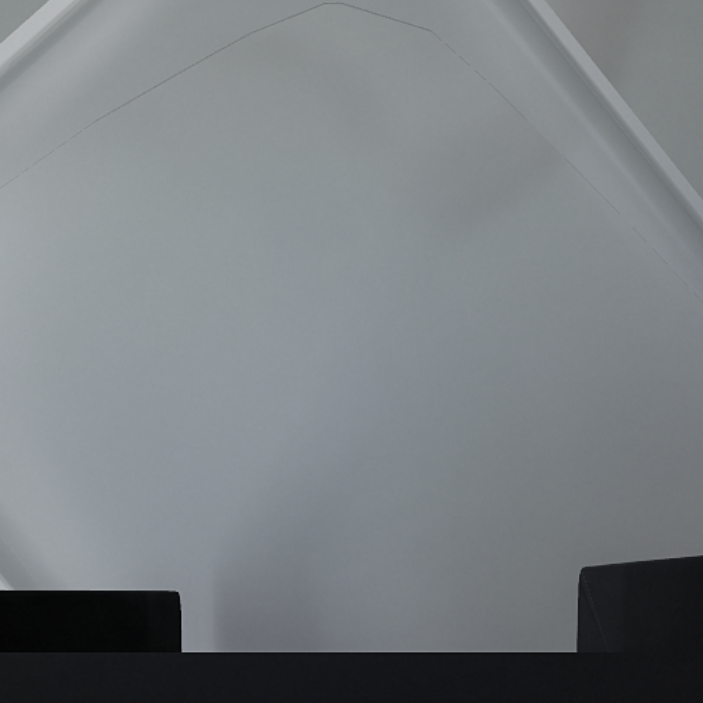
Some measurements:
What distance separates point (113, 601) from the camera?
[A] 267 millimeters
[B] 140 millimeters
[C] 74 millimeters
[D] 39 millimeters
C
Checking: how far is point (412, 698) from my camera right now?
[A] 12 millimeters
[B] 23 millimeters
B
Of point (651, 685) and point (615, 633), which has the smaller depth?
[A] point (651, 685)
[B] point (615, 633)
A
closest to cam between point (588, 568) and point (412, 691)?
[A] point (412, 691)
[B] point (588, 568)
A
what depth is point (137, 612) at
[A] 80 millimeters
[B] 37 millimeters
A
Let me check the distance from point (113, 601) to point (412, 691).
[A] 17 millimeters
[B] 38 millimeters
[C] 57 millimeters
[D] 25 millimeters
C
